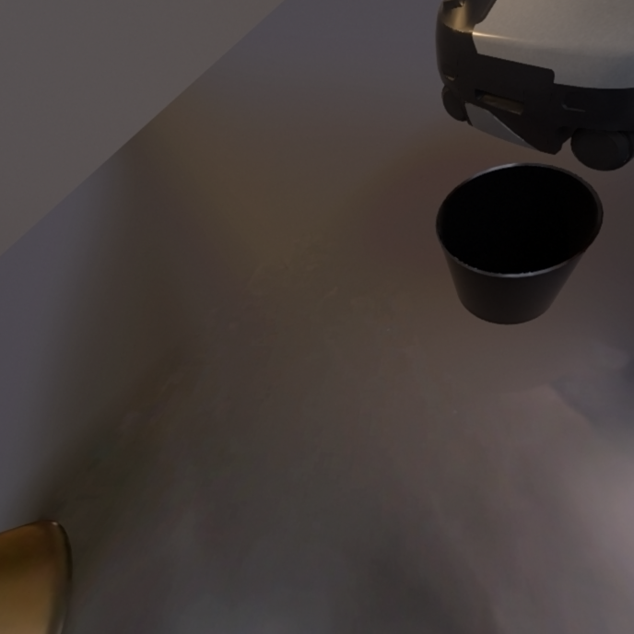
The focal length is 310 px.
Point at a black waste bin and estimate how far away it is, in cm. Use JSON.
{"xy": [507, 238], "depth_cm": 78.9}
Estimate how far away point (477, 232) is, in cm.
77.8
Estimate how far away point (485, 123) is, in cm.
91.6
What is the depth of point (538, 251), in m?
0.76
